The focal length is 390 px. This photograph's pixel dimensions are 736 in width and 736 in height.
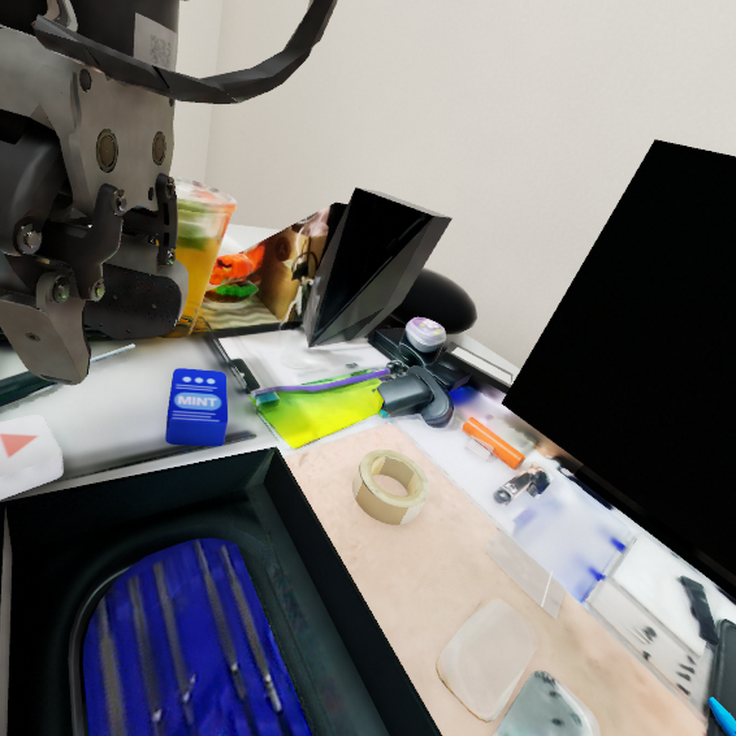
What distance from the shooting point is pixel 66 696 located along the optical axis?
5.21 inches

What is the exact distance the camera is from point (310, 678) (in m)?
0.166

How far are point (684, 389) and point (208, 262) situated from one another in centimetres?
44.8

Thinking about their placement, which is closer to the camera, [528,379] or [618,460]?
[618,460]

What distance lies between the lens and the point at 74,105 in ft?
0.349

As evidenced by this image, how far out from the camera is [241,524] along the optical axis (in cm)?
20.3

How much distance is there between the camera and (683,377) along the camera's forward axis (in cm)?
33.7

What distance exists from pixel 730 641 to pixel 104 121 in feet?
1.589

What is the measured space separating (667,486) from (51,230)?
470 millimetres

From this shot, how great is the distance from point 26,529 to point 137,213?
0.448 ft

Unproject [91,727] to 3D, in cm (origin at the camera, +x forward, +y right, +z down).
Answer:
(13.5, -9.3, 12.0)

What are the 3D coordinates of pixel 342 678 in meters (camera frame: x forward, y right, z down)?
(0.160, -0.010, 0.124)

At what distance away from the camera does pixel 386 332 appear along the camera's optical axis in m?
0.551

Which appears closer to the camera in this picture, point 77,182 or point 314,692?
point 77,182

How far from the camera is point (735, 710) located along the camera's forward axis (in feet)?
0.829

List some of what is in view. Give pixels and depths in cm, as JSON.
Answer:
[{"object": "black open box", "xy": [47, 585], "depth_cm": 15.4}, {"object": "masking tape roll", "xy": [364, 493], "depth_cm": 29.0}, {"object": "clear plastic container", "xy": [550, 734], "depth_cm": 20.8}]

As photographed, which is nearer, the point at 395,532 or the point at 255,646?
the point at 255,646

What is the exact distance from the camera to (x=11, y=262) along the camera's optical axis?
0.378 feet
